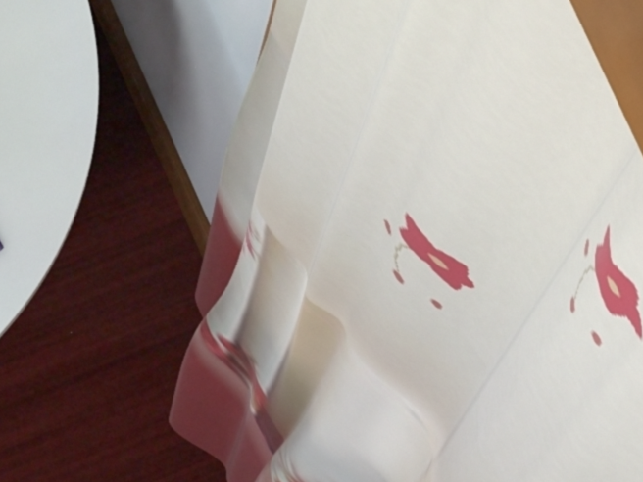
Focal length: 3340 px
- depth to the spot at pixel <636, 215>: 6.6 ft
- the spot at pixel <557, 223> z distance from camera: 7.6 ft
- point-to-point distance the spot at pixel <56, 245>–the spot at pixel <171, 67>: 1.9 ft
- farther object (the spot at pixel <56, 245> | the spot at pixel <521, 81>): The spot at pixel <56, 245>
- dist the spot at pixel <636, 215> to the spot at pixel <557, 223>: 1.0 ft
